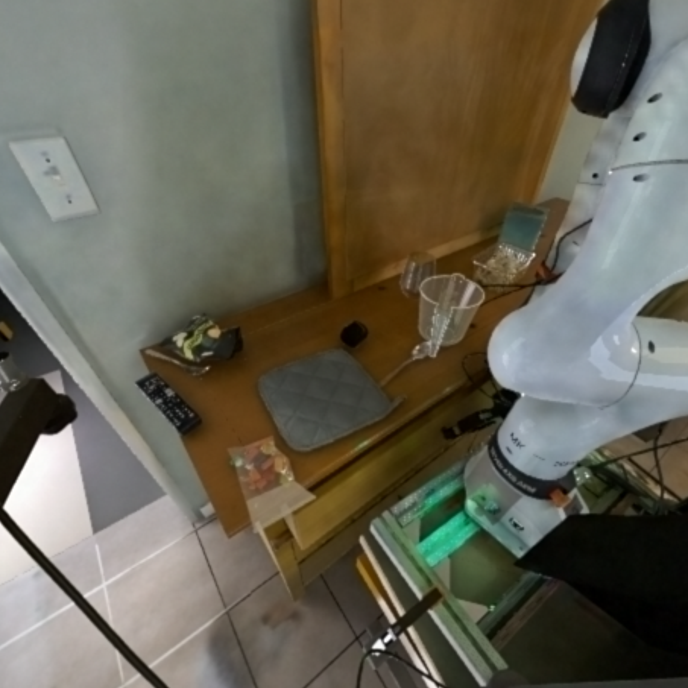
Is the surface at 340,430 more in the foreground than the black snack bag at 208,340? (yes/no)

Yes

Checking: how far is the gray quilted mat at 306,413 from my camera right now? Reply in plain English.

That's 61.2 centimetres.

Find the real distance, not the image one, between the surface at 471,467 and the translucent plastic measuring jug at 438,312. Reply in plain English.

It comes to 30.8 centimetres.

Under 90 centimetres from the camera, the black remote control at 170,404? (yes/no)

Yes

Which of the surface at 90,265 or the surface at 473,119 is the shorter distance from the camera? Reply in plain English.

The surface at 90,265 is the nearer one.

distance from camera to the translucent plastic measuring jug at 438,312? Reply in plain English.

The translucent plastic measuring jug at 438,312 sits about 69.0 centimetres away.

What depth would a depth sensor at the camera report for the surface at 14,515? Reply in plain English.

127.8 centimetres from the camera.

Where along the depth axis is the surface at 658,406, counting from the camera? Reply in plain English.

I'd say 35.2 centimetres.

